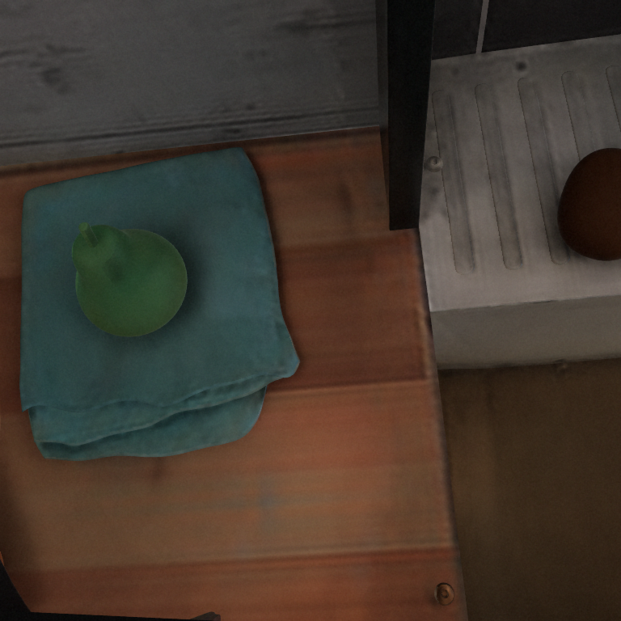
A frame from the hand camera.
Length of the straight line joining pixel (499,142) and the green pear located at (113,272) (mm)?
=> Around 164 millimeters.
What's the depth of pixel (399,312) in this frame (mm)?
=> 258 millimeters, roughly.
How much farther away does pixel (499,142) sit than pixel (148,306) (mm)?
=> Pixel (499,142) is 42 millimeters farther back.
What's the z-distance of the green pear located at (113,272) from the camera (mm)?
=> Its depth is about 220 millimeters.
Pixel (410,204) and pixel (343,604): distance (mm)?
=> roughly 144 millimeters
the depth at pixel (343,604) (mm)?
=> Pixel (343,604) sits about 227 millimeters away.
